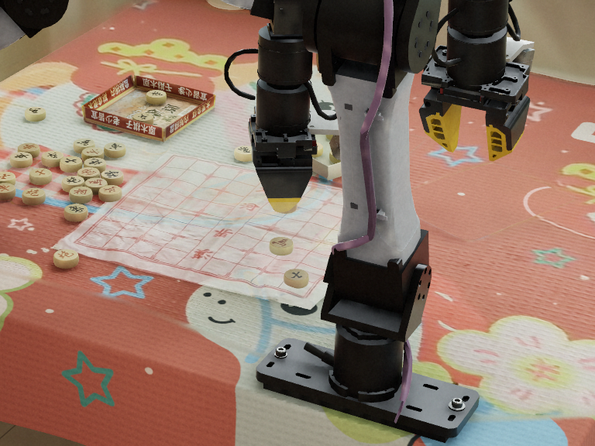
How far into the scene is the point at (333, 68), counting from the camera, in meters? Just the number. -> 1.25
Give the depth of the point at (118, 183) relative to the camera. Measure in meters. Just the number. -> 1.82
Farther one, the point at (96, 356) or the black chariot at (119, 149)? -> black chariot at (119, 149)
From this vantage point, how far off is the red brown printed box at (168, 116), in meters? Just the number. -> 2.00
